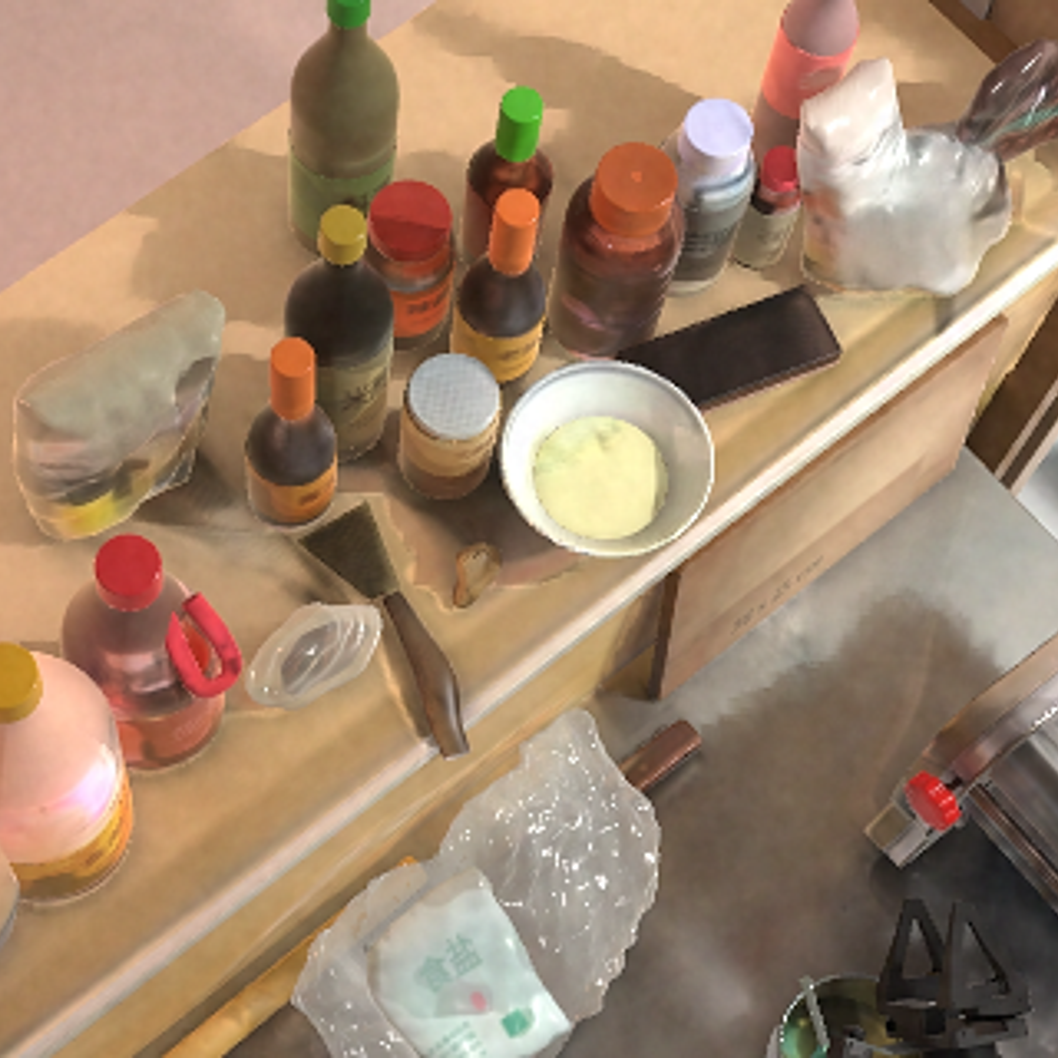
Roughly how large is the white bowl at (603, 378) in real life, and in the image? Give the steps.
True size ≈ 16.4 cm
Edges: (500, 459), (713, 459)
Size in pixels = 713 - 500 = 213 px
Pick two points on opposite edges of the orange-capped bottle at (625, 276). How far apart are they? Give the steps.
True size ≈ 8.9 cm
Edges: (555, 259), (667, 286)
Size in pixels = sqrt((667 - 555)^2 + (286 - 259)^2) = 115 px
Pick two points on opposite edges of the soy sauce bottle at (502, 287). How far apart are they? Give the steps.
True size ≈ 6.3 cm
Edges: (463, 281), (544, 294)
Size in pixels = sqrt((544 - 463)^2 + (294 - 281)^2) = 82 px
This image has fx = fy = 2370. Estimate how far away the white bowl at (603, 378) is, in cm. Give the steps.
Distance = focal length * true size / size in pixels = 2370 * 16.4 / 213 = 182.5 cm
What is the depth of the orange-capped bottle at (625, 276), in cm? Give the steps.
Distance = focal length * true size / size in pixels = 2370 * 8.9 / 115 = 183.4 cm
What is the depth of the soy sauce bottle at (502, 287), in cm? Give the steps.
Distance = focal length * true size / size in pixels = 2370 * 6.3 / 82 = 182.1 cm
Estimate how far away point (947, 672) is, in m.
2.163
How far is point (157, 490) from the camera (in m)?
1.822
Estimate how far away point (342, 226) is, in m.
1.628
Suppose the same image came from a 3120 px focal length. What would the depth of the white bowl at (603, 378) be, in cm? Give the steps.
Distance = focal length * true size / size in pixels = 3120 * 16.4 / 213 = 240.2 cm
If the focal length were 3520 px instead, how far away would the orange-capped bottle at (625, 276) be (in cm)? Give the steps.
Distance = focal length * true size / size in pixels = 3520 * 8.9 / 115 = 272.4 cm
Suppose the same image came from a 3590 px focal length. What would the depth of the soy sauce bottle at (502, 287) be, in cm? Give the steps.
Distance = focal length * true size / size in pixels = 3590 * 6.3 / 82 = 275.8 cm
